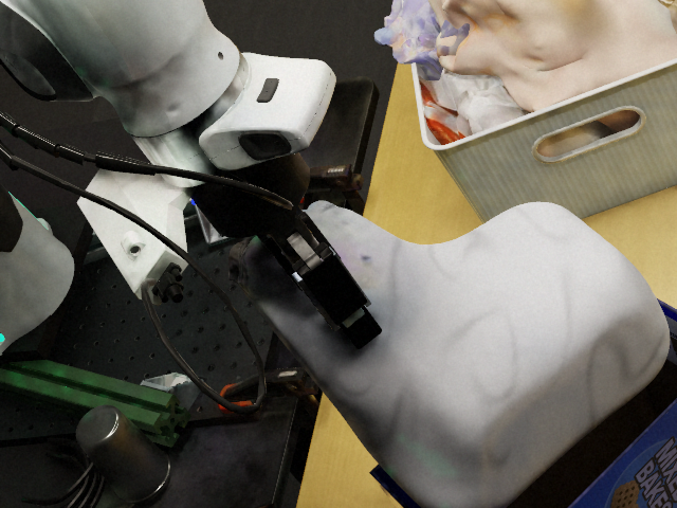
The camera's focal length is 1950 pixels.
How broad is the metal cup at column 132, row 459 (m)?

0.06 m

How long is the metal cup at column 132, row 459 from one end to the other (m)?

0.11 m

